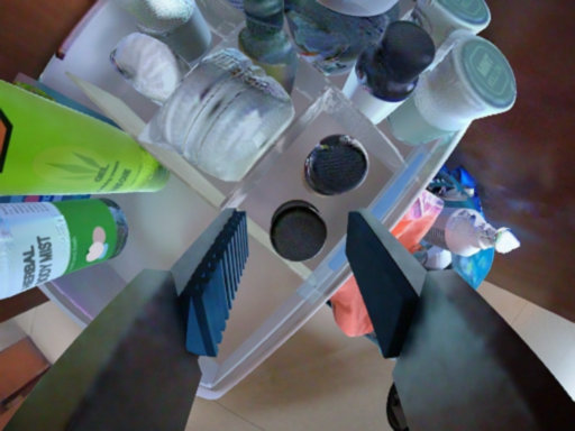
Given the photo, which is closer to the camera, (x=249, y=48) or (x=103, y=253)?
(x=249, y=48)

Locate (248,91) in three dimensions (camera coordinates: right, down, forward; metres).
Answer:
(-0.015, -0.048, 0.092)

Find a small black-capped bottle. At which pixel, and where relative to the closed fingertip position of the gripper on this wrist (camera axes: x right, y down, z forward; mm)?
(291, 230), offset (-2, -1, 1)

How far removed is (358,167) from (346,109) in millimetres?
48

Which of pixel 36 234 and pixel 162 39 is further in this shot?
pixel 162 39

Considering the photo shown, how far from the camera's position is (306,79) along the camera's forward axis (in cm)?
11.9

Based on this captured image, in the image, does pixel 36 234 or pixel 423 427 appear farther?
pixel 36 234

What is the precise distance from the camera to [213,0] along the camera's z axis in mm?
95

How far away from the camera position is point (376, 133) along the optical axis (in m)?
0.12

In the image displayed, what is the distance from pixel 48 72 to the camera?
0.08 metres

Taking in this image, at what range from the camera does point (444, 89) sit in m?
0.08

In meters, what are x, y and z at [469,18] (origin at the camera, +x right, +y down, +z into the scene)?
(0.070, -0.076, 0.062)

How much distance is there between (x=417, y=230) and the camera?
242 mm

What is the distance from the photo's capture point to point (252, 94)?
9.3cm

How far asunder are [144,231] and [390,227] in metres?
0.14

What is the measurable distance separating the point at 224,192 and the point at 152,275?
11.3cm

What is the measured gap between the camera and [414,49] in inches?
2.63

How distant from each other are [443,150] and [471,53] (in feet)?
0.20

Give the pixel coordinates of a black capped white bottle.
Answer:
(374, 78)
